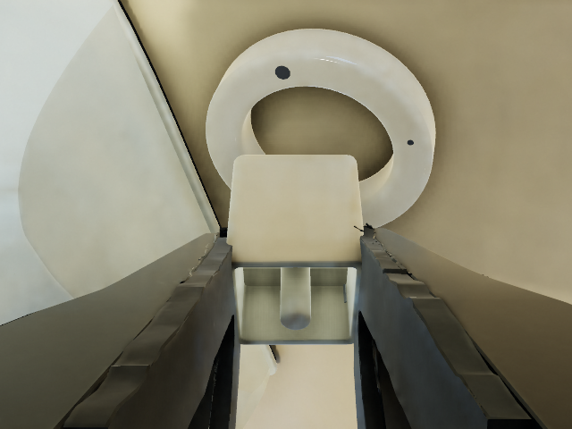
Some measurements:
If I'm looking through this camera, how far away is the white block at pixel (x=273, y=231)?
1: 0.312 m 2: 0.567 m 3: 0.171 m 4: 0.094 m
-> 4: 0.094 m
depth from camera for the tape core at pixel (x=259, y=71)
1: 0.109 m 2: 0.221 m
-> 1: 0.109 m
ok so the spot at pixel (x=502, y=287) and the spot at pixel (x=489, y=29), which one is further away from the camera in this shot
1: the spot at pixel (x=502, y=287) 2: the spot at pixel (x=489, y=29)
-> 2: the spot at pixel (x=489, y=29)
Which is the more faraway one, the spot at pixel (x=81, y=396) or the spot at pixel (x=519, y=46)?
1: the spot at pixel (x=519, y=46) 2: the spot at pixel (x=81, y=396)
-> 1: the spot at pixel (x=519, y=46)
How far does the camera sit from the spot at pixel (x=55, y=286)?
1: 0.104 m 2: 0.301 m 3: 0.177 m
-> 1: 0.104 m
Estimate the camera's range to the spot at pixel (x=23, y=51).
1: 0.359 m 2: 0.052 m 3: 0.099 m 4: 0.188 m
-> 3: 0.099 m
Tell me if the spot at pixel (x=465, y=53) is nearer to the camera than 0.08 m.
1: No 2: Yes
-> 1: No
